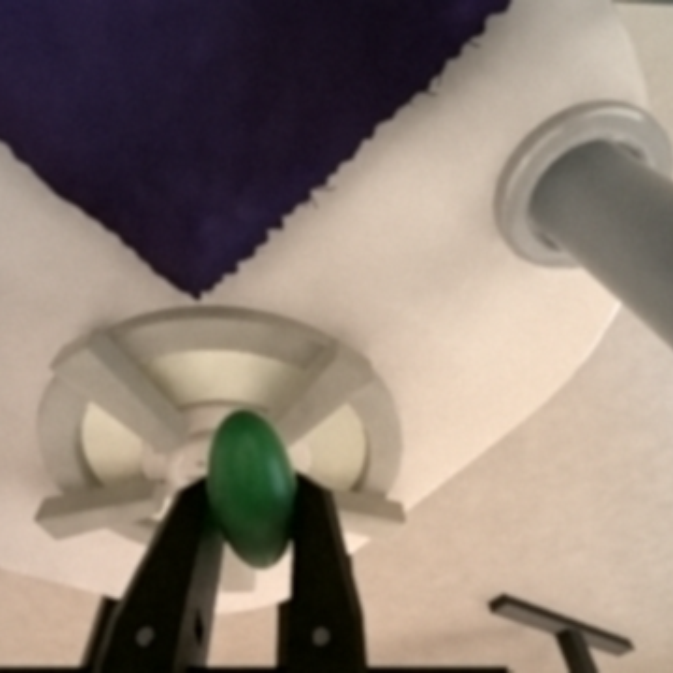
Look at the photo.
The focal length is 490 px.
Input: For a two-finger grasp, how wide is the green ellipsoid in cm?
Output: 1.9 centimeters
Input: Camera distance of the green ellipsoid in cm?
Output: 10.6 centimeters
